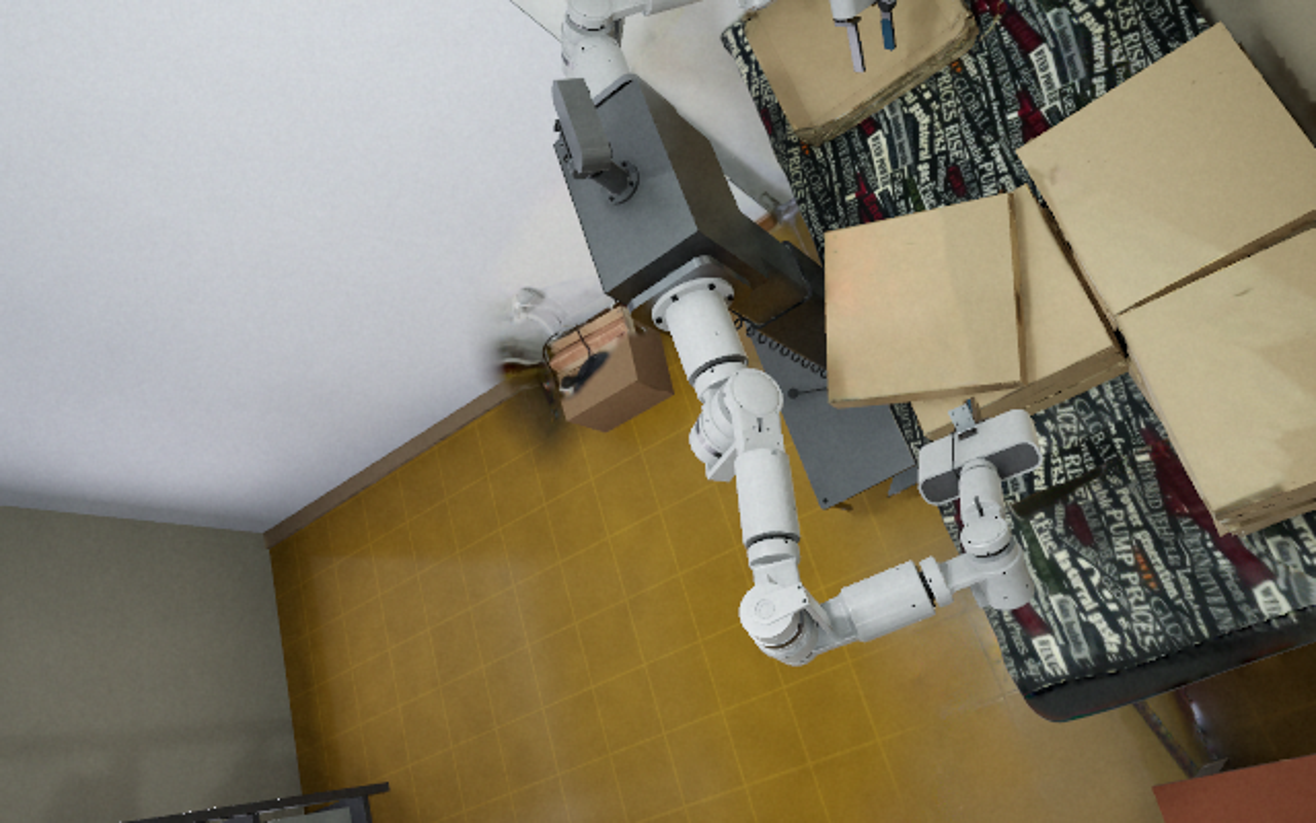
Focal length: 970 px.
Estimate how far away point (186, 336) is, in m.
2.66
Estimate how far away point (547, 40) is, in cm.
210.0
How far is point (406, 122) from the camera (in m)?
2.19
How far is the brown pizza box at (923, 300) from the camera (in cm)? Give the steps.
Actual span: about 32.2 cm
Edge pixels: (826, 309), (1019, 292)
Span in pixels = sqrt((1019 - 826)^2 + (309 - 292)^2) = 194 px
Depth = focal length * actual span / span in pixels = 970 * 32.2 / 194 = 161.0 cm
